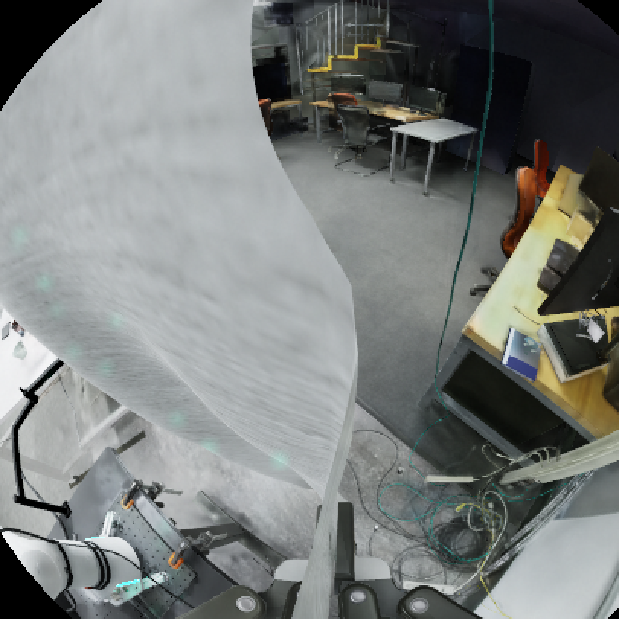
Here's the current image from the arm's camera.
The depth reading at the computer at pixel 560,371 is 62.7 cm.
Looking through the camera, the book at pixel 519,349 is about 72.2 cm away.
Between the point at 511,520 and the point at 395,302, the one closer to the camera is the point at 511,520.
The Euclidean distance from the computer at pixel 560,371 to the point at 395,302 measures 132.7 cm.
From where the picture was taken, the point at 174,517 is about 111.4 cm away.
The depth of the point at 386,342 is 171.3 cm.
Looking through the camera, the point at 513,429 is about 96.9 cm away.
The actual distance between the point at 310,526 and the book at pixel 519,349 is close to 124.0 cm.
